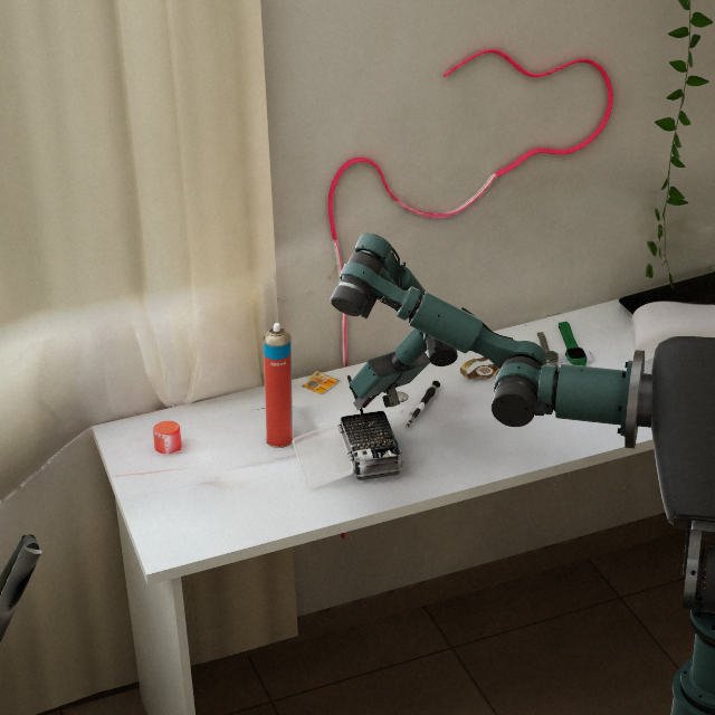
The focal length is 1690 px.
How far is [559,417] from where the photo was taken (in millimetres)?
2871

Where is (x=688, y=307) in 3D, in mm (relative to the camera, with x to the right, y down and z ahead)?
(729, -109, 3721)

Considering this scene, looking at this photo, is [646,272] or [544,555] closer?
[646,272]

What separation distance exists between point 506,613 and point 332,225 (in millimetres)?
1155

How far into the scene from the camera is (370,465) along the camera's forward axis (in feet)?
10.744

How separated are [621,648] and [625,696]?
0.160 metres

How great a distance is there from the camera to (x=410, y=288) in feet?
9.587

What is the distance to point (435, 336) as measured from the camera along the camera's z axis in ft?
9.607

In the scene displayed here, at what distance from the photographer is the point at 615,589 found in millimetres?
4147

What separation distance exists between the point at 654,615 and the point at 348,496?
45.18 inches

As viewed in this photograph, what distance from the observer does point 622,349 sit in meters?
3.673

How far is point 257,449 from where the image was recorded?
339.0 centimetres

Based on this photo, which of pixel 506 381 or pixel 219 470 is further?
pixel 219 470

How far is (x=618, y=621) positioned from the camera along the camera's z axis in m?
4.046

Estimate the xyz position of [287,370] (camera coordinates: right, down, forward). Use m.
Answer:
(-0.137, 0.025, 3.314)

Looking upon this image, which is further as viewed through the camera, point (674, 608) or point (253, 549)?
point (674, 608)

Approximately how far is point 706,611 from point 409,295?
72.4cm
